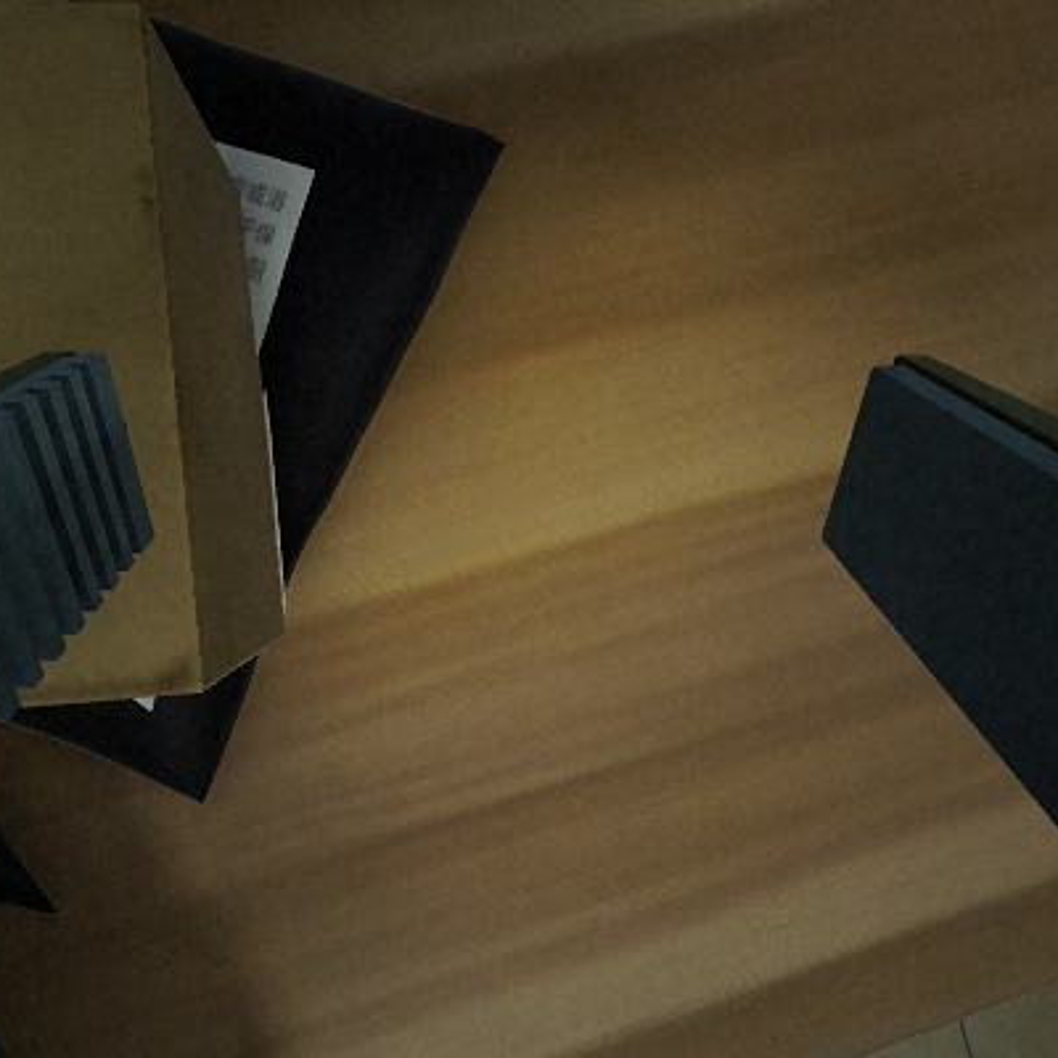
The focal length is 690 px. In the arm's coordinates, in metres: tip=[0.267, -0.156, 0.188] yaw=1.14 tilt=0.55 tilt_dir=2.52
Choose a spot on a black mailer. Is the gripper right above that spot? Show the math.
Black mailer: at (366, 284)
Where the gripper would land: (429, 508)
Gap right in the picture: about -0.020 m
Gap up in the picture: about 0.063 m
Picture right, in the arm's axes = (cos(yaw), sin(yaw)) = (cos(1.14), sin(1.14)) = (0.418, 0.909)
Picture up, in the arm's axes = (-sin(yaw), cos(yaw)) = (-0.909, 0.418)
Move = gap right * picture right + gap up * picture up = -0.020 * (0.418, 0.909) + 0.063 * (-0.909, 0.418) = (-0.066, 0.008) m
Goal = tip + move = (0.267, -0.156) + (-0.066, 0.008) = (0.201, -0.148) m
Distance to move = sqrt((-0.066)^2 + 0.008^2) = 0.066 m
Lined up (within 0.02 m)? 0.066 >= 0.02, so no
